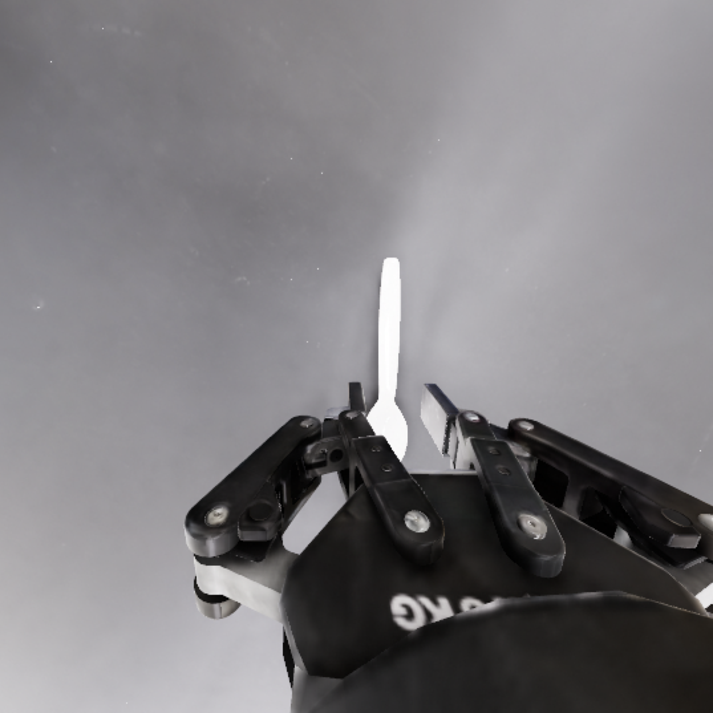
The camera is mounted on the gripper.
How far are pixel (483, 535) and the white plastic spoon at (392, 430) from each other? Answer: 13.6 cm
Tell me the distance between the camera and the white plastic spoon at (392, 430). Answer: 20.9 cm
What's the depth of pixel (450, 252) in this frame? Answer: 17.5 cm
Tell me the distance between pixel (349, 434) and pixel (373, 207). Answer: 12.9 cm
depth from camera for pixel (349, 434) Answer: 10.7 cm
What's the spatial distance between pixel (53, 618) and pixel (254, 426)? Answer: 28.4 cm
